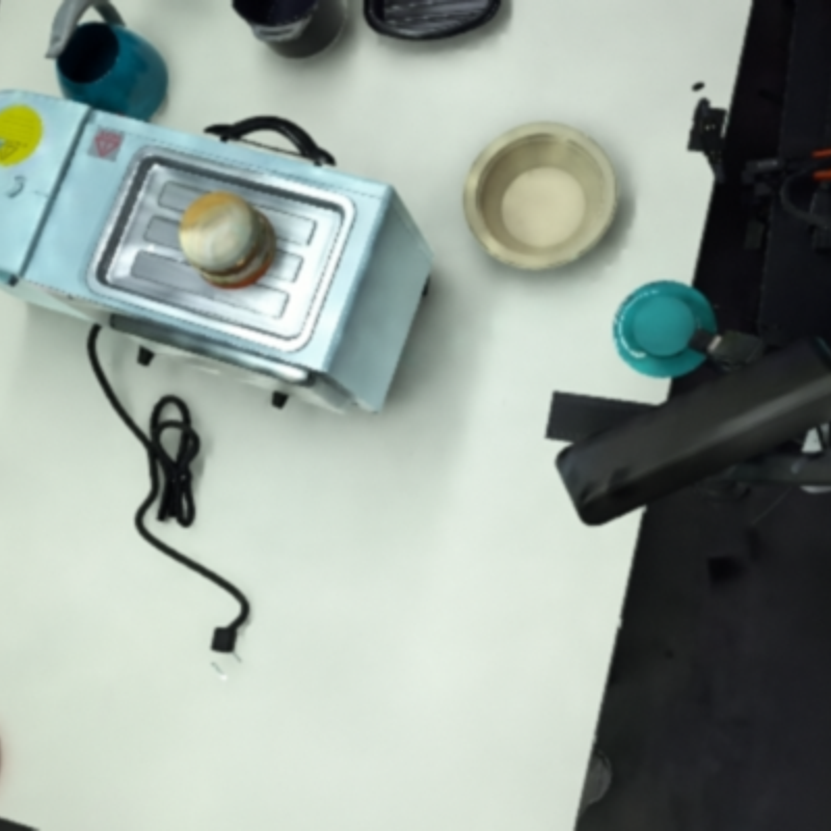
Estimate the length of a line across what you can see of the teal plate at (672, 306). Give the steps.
True span ≈ 10.0 cm
Edges: (664, 280), (664, 377)
Span in the image = 377 - 280 = 97 px
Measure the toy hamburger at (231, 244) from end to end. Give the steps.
True span ≈ 8.5 cm
Edges: (191, 204), (262, 276)
Span in the image = √((262 - 191)² + (276 - 204)²) = 101 px
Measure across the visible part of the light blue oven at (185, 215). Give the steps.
True span ≈ 21.9 cm
Edges: (135, 342), (222, 124)
Span in the image = √((222 - 135)² + (342 - 124)²) = 235 px
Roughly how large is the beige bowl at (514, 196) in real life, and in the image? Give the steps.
True span ≈ 15.6 cm
Edges: (486, 248), (594, 141)
Span in the image = √((594 - 486)² + (248 - 141)²) = 152 px
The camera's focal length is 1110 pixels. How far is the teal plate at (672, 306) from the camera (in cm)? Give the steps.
Depth = focal length · true span / span in the image = 1110 · 10.0 / 97 = 114.4 cm
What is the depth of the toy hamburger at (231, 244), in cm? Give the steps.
Depth = focal length · true span / span in the image = 1110 · 8.5 / 101 = 93.4 cm
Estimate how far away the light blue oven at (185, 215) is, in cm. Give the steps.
Depth = focal length · true span / span in the image = 1110 · 21.9 / 235 = 103.4 cm
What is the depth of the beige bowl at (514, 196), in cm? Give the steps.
Depth = focal length · true span / span in the image = 1110 · 15.6 / 152 = 113.9 cm
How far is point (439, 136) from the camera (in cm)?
120.2
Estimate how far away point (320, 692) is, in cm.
110.0
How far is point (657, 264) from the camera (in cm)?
112.8
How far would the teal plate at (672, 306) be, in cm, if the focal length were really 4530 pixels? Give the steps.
Depth = focal length · true span / span in the image = 4530 · 10.0 / 97 = 467.0 cm
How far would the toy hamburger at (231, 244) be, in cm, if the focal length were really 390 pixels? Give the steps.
Depth = focal length · true span / span in the image = 390 · 8.5 / 101 = 32.8 cm
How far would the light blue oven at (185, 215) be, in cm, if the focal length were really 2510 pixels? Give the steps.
Depth = focal length · true span / span in the image = 2510 · 21.9 / 235 = 233.9 cm
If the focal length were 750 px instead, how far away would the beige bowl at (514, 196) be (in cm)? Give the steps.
Depth = focal length · true span / span in the image = 750 · 15.6 / 152 = 77.0 cm
